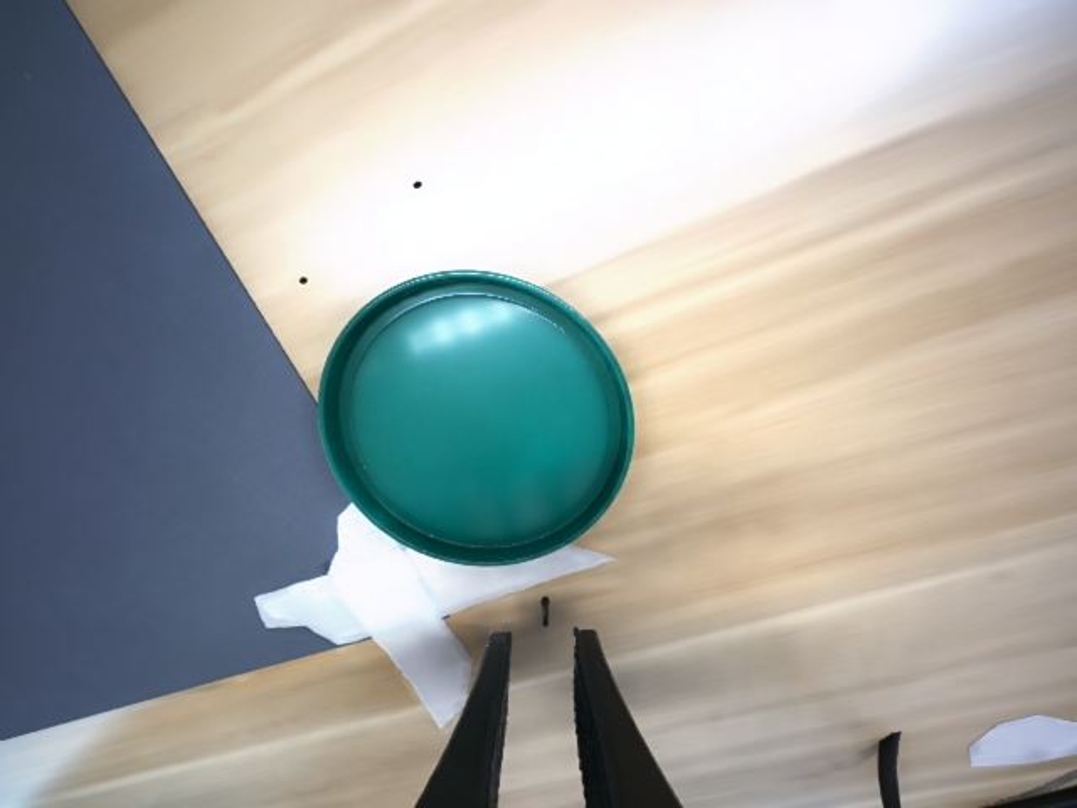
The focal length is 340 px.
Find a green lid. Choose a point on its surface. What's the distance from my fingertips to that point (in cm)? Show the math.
Where the fingertips would meet: pixel (541, 651), depth ≈ 10.6 cm
Green lid: pixel (477, 451), depth ≈ 9.7 cm
Forward = object depth - fingertip depth = 9.7 - 10.6 = -0.9 cm
Right of the fingertips ≈ -1.9 cm
Down from the fingertips ≈ -6.5 cm
Distance = √(forward² + right² + down²) = √((-0.9)² + (-1.9)² + (-6.5)²) = 6.8 cm
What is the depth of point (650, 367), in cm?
9.4
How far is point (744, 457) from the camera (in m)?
0.103
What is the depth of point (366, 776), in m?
0.159
